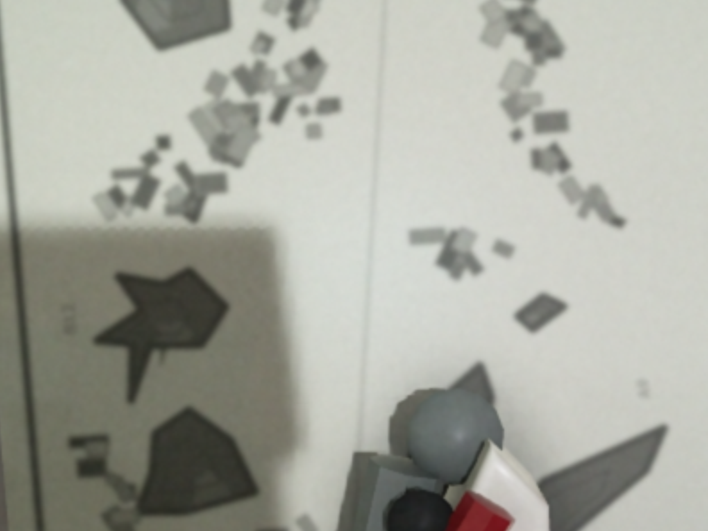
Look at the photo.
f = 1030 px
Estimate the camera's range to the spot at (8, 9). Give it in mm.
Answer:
113 mm
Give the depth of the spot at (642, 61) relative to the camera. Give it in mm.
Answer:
111 mm
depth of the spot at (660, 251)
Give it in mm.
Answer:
111 mm
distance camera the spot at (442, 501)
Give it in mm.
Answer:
98 mm
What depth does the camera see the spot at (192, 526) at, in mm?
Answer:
114 mm
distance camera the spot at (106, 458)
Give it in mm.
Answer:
114 mm
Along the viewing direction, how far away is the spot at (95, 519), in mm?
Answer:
114 mm
